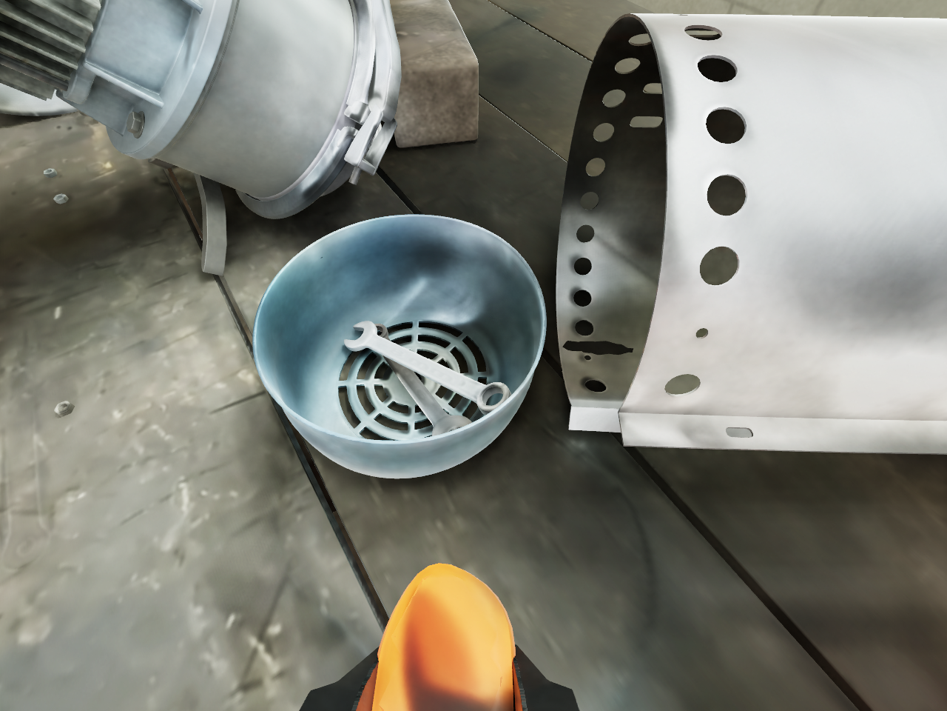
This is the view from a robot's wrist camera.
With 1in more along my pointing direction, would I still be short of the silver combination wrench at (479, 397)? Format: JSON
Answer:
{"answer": true}
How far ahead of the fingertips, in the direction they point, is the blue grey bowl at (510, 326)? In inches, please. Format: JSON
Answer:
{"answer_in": 5.0}
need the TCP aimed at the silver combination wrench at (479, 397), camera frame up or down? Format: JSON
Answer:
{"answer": "up"}
